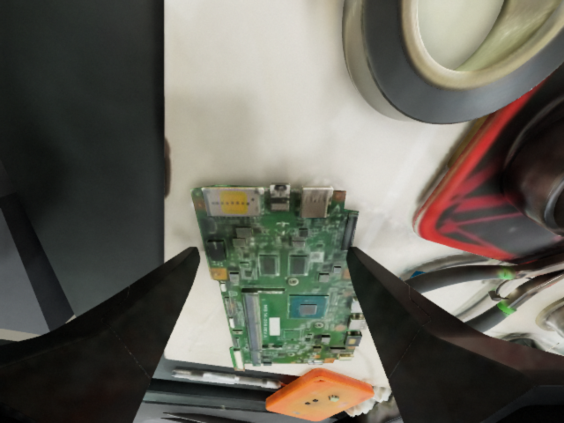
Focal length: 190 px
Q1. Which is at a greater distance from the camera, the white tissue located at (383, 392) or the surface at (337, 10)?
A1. the white tissue located at (383, 392)

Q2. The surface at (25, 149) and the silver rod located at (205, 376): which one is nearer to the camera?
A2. the surface at (25, 149)

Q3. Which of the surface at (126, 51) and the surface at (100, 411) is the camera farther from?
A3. the surface at (126, 51)

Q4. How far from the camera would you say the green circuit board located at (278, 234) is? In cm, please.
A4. 10.5 centimeters

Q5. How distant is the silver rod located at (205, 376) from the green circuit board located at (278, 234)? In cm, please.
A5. 21.0 centimeters

